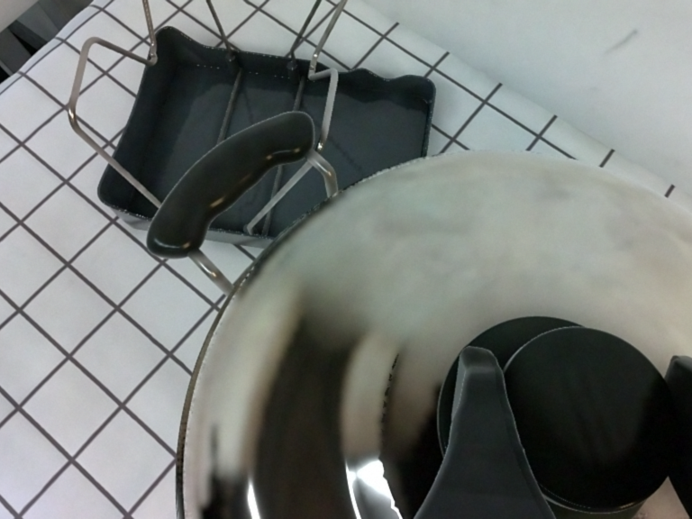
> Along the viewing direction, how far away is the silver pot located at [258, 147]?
It's about 21.5 cm away.
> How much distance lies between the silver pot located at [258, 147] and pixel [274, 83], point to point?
21.0 cm
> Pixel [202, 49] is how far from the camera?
About 39.7 cm from the camera.
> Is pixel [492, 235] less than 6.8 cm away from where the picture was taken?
no
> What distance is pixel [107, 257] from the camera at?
Roughly 36.8 cm.
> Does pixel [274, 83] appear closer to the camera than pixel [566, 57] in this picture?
no
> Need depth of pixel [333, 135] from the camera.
Depth: 38.9 cm.
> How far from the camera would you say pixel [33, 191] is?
It's 38.7 cm away.
